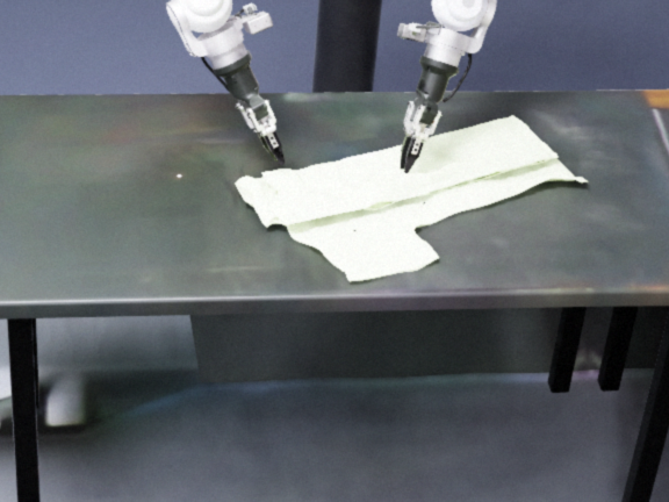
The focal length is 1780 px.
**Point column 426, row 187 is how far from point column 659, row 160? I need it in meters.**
0.45

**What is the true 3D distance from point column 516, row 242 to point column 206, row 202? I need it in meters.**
0.53

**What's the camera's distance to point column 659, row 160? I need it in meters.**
3.21

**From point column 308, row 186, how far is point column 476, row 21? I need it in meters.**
0.40

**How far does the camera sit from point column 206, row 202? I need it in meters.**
3.01

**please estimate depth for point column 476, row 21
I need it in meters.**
3.04

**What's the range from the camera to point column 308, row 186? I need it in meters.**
3.04

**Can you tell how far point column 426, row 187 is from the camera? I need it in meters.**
3.06

